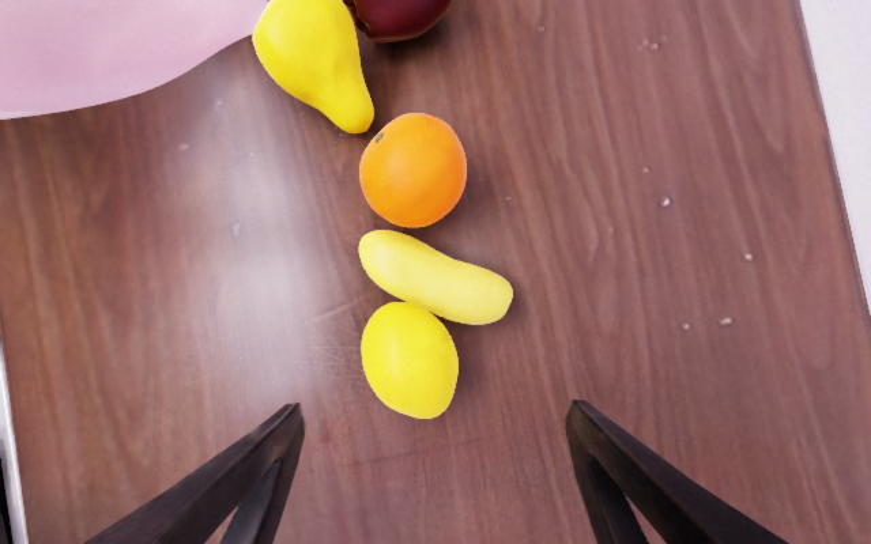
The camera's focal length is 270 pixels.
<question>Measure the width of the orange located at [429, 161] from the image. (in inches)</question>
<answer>2.7 inches</answer>
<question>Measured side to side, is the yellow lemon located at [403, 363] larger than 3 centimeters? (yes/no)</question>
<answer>yes</answer>
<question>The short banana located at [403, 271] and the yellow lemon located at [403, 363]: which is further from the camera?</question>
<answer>the short banana</answer>
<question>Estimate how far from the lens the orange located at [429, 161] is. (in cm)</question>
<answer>15.2 centimeters</answer>
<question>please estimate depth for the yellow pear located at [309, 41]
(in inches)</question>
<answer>6.5 inches</answer>
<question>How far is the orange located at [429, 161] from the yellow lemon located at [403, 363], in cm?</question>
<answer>11.6 centimeters</answer>
